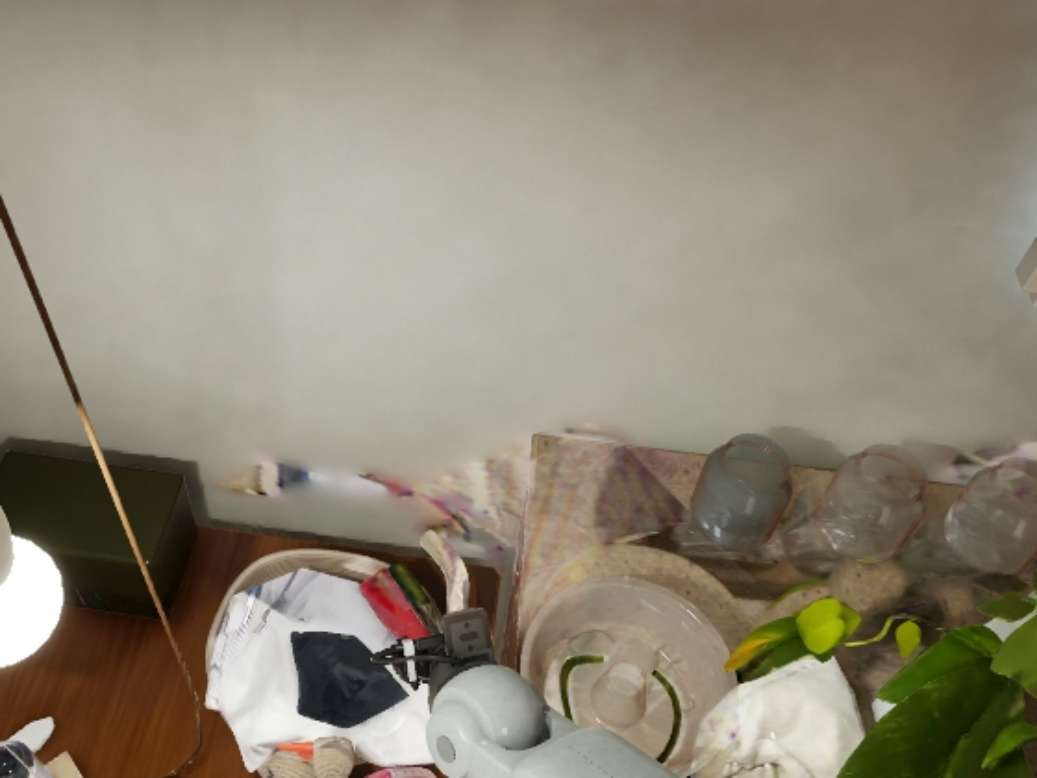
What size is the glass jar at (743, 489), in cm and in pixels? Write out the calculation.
True size ~ 14.0 cm
Edge pixels: (716, 544), (768, 439)
Size in the image = sqrt((768 - 716)**2 + (544 - 439)**2) = 117 px
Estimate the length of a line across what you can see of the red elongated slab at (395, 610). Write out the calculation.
True size ~ 6.3 cm
Edge pixels: (379, 621), (423, 592)
Size in the image = sqrt((423 - 379)**2 + (621 - 592)**2) = 53 px
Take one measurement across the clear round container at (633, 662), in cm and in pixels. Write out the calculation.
True size ~ 21.9 cm
Edge pixels: (536, 615), (736, 713)
Size in the image = sqrt((736 - 536)**2 + (713 - 615)**2) = 223 px
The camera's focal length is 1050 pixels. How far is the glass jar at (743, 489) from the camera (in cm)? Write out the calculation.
Depth = focal length * true size / size in the image = 1050 * 14.0 / 117 = 125.6 cm
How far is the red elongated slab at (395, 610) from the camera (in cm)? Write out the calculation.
Depth = focal length * true size / size in the image = 1050 * 6.3 / 53 = 124.8 cm
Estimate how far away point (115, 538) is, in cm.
127.1
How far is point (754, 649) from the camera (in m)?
1.083
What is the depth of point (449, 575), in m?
1.272
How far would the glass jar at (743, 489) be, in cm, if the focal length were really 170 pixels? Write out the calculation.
Depth = focal length * true size / size in the image = 170 * 14.0 / 117 = 20.3 cm
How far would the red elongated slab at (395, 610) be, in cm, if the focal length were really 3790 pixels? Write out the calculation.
Depth = focal length * true size / size in the image = 3790 * 6.3 / 53 = 450.5 cm
